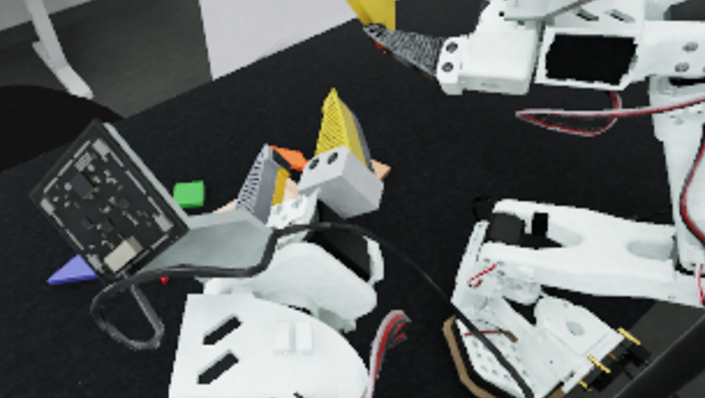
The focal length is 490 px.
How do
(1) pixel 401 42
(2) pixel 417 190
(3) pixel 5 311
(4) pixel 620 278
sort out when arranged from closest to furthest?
(1) pixel 401 42 → (4) pixel 620 278 → (3) pixel 5 311 → (2) pixel 417 190

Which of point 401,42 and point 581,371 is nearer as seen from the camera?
point 401,42

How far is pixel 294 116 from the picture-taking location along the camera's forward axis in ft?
2.30

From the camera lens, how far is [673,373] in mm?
215

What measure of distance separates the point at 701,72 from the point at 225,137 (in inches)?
20.70

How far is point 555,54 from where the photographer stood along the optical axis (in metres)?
0.26

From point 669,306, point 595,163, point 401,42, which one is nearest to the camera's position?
point 401,42

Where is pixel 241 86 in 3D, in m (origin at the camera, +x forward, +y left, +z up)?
(0.747, 0.182, 0.174)

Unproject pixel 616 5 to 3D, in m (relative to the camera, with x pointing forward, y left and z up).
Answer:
(0.263, -0.119, 0.092)

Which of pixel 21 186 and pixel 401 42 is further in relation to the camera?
pixel 21 186

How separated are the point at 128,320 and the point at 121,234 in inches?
15.05

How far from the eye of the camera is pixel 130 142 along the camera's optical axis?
64.2 centimetres

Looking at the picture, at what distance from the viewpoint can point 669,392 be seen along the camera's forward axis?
223 mm

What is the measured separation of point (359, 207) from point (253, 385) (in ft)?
0.27

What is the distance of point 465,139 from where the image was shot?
684 mm

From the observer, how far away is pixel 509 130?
2.305 ft

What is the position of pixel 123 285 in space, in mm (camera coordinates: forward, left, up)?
(122, 62, -23)

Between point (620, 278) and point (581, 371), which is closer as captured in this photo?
point (620, 278)

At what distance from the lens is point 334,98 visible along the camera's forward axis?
9.18 inches

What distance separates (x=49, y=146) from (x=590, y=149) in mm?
904

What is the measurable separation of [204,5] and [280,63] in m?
0.57

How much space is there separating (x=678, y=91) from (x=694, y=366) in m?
0.13

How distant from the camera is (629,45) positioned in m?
0.25
